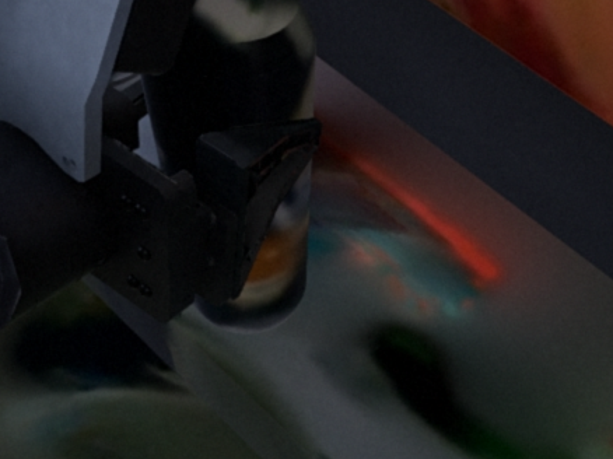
The depth of the surface at <476, 147> is 0.559 m.
The distance between the lens and the surface at <160, 116> is 0.324 m.
From the camera's viewpoint, the farther of the surface at <18, 191> and the surface at <206, 273> is the surface at <206, 273>.
Looking at the surface at <21, 34> and the surface at <248, 143>, what sits nearer the lens is the surface at <21, 34>.
